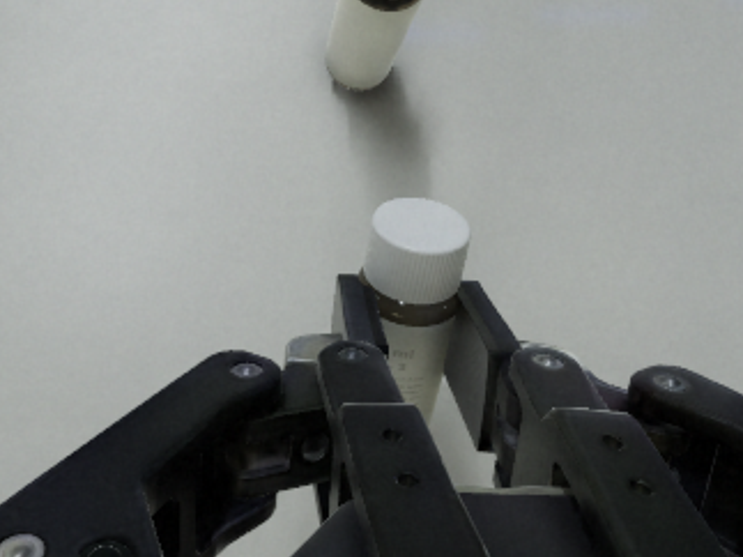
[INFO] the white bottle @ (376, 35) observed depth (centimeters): 22
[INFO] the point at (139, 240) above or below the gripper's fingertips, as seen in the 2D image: above
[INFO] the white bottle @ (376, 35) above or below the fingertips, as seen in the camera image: above
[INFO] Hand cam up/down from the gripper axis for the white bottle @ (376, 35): up
